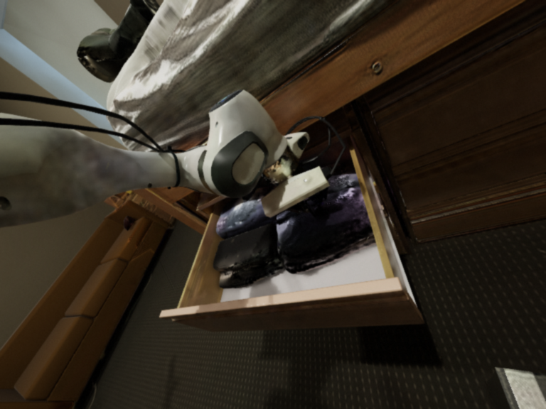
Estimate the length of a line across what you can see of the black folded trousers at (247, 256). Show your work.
Actual span ≈ 17.8 cm
Edge pixels: (239, 234), (256, 281)
Span in pixels = sqrt((256 - 239)^2 + (281 - 234)^2) = 50 px
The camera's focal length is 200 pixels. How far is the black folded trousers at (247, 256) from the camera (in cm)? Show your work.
Distance = focal length * actual span / span in pixels = 200 * 17.8 / 50 = 71.2 cm
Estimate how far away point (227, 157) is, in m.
0.302
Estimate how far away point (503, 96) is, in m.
0.465
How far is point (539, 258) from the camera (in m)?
0.704
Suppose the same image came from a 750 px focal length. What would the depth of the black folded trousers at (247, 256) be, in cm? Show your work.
Distance = focal length * actual span / span in pixels = 750 * 17.8 / 50 = 267.0 cm
